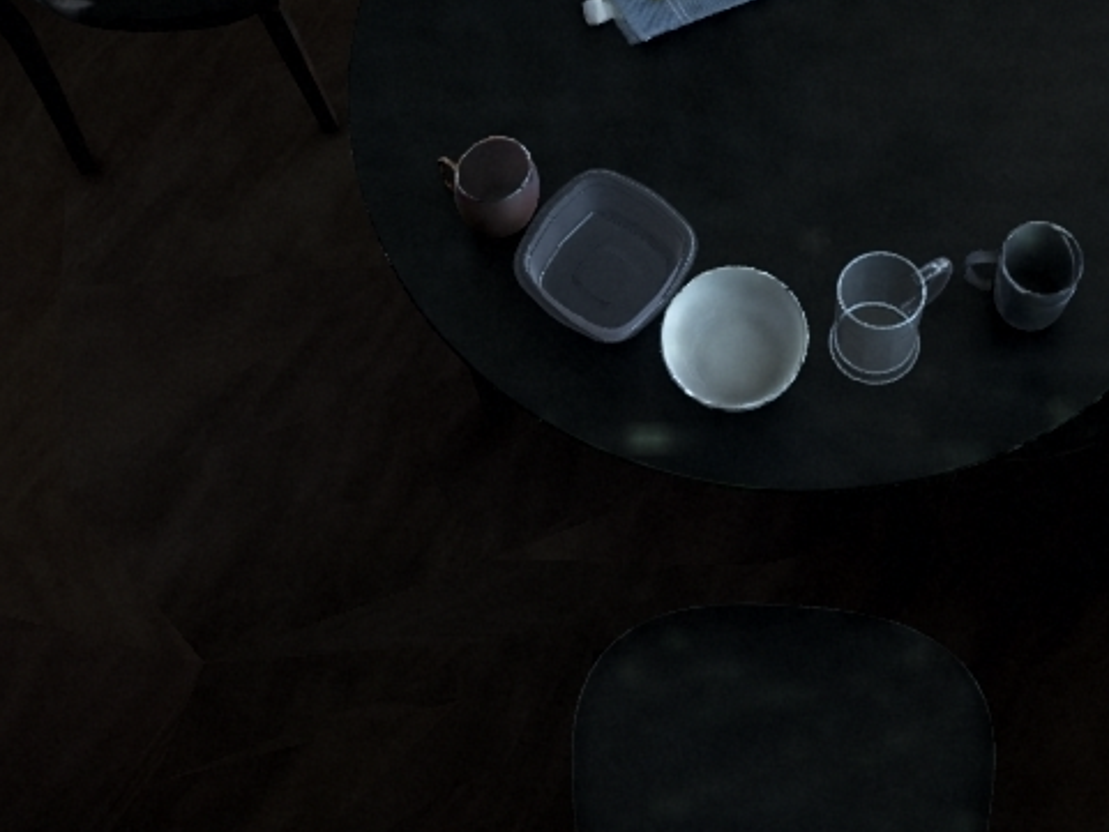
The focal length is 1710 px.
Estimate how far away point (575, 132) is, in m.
2.004
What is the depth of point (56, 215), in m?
2.890
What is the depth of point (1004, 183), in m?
1.926
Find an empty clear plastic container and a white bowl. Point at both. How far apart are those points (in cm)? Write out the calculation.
Empty clear plastic container: at (605, 233), depth ≈ 195.0 cm
White bowl: at (720, 349), depth ≈ 187.5 cm
Gap in the image plane ≈ 18.1 cm
Depth gap = 195.0 - 187.5 = 7.5 cm
Total distance = sqrt(gap in the image plane^2 + depth gap^2) = sqrt(18.1^2 + 7.5^2) = 19.6 cm
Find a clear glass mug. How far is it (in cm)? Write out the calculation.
Position in the image: (865, 286)
Opposite edges: (837, 292), (917, 325)
Apparent size = sqrt((917 - 837)^2 + (325 - 292)^2) = 87 px
True size ≈ 8.7 cm
Depth = focal length * true size / apparent size = 1710 * 8.7 / 87 = 171.0 cm
